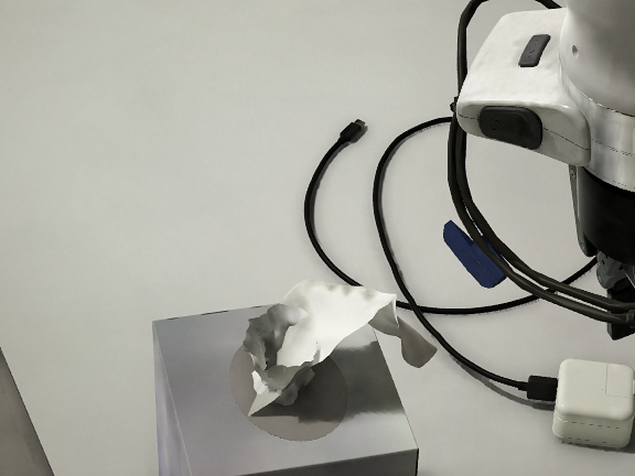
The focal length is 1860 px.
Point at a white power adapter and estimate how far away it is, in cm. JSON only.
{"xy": [589, 408], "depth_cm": 104.8}
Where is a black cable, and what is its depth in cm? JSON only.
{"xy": [465, 361], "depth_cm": 109.6}
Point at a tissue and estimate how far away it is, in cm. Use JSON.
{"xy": [293, 325], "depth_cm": 90.7}
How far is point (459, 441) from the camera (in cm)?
106.1
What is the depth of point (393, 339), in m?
1.123
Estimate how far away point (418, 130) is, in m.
1.285
